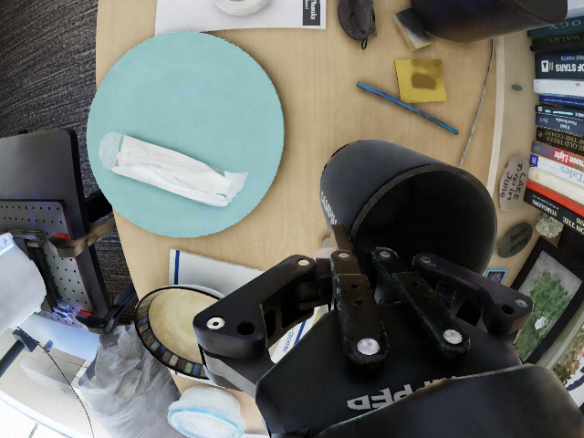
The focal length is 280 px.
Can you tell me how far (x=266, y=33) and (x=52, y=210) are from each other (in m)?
0.44

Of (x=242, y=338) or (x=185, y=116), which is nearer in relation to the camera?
(x=242, y=338)

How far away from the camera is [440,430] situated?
0.091 feet

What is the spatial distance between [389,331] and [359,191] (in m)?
0.10

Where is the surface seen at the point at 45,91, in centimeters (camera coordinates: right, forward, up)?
(-124.4, 92.9, 64.1)

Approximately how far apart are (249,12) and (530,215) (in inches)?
20.17

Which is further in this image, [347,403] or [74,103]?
[74,103]

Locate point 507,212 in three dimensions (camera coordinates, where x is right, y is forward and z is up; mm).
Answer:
(336, 350, 11)

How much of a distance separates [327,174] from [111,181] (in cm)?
29.8

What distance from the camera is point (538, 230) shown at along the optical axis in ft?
1.15

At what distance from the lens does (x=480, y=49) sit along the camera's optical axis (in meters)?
0.28

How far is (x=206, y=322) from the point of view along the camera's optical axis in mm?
80

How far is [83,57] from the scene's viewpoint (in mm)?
890

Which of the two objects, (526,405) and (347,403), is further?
(347,403)

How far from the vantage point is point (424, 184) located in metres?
0.24

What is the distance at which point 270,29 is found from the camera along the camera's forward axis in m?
0.28

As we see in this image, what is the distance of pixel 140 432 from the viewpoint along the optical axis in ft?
1.44
